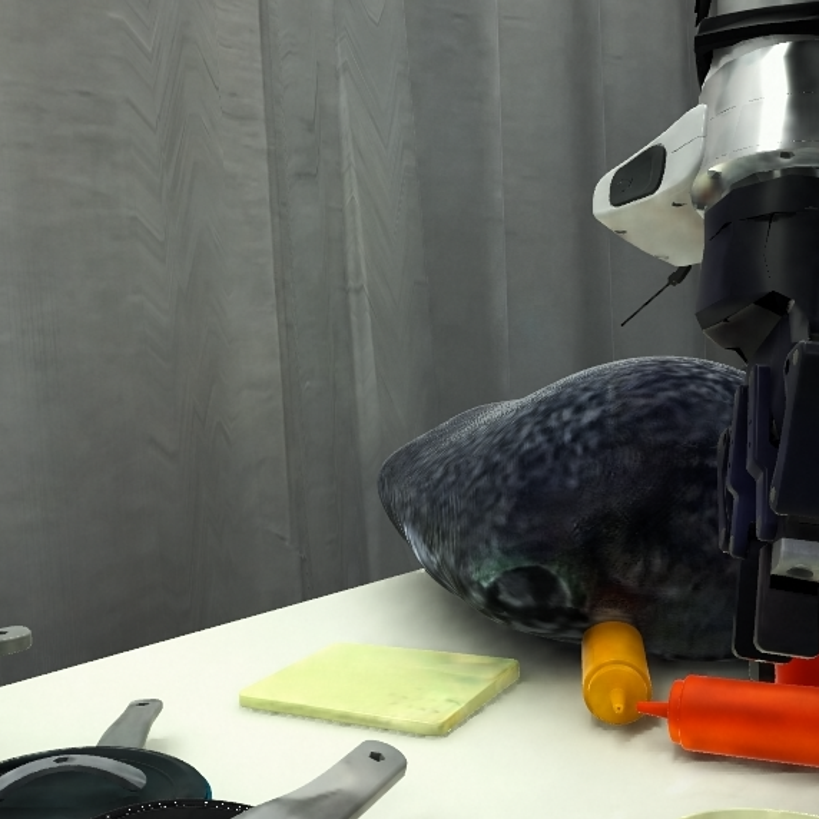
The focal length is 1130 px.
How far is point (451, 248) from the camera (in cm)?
149.0
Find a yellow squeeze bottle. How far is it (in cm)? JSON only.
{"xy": [617, 669], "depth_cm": 59.1}
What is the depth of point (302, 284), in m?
1.256
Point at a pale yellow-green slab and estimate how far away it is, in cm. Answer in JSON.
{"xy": [448, 682], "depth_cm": 65.7}
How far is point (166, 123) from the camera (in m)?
1.112
